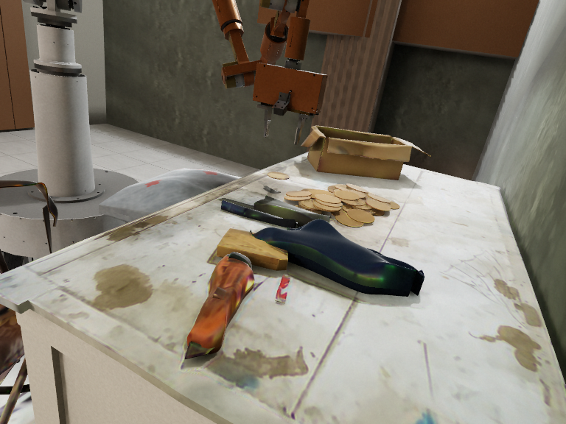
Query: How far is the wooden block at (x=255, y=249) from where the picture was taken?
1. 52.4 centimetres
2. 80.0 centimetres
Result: 1.
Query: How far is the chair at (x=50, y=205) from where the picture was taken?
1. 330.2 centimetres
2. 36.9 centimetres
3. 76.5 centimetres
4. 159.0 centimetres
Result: 3.
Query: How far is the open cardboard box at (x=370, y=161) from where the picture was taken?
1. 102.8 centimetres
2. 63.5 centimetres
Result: 1.
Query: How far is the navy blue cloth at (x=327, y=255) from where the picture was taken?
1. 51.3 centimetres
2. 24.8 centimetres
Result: 1.
